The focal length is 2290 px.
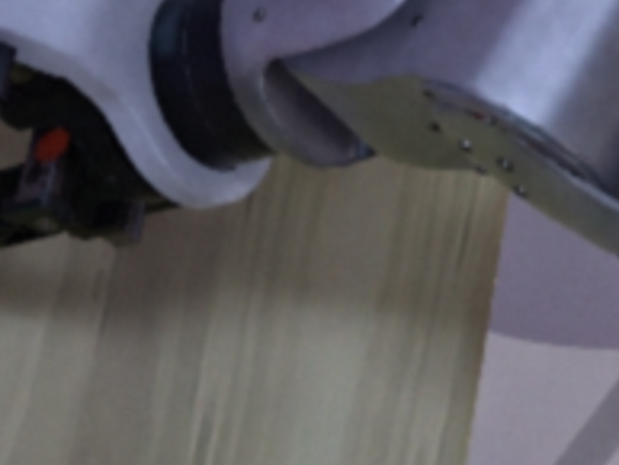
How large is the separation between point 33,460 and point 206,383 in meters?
0.058

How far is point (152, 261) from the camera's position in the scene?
716mm

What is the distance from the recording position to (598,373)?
1567 millimetres

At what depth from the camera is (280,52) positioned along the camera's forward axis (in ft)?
1.842

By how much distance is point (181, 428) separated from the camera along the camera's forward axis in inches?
27.27

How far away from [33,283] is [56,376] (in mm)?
31

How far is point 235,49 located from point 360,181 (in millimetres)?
178

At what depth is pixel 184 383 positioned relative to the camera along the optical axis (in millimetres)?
699

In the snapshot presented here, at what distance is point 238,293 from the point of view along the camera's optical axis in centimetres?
71.6

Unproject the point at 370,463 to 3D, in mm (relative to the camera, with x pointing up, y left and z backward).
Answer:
(-70, -19, -698)

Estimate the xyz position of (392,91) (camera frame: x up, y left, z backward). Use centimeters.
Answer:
(3.3, -2.0, -54.4)

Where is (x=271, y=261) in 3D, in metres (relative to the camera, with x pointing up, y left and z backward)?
(-0.009, 0.012, -0.723)

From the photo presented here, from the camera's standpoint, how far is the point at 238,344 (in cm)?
70.8

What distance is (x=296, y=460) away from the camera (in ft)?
2.278

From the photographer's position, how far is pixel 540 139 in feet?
1.673
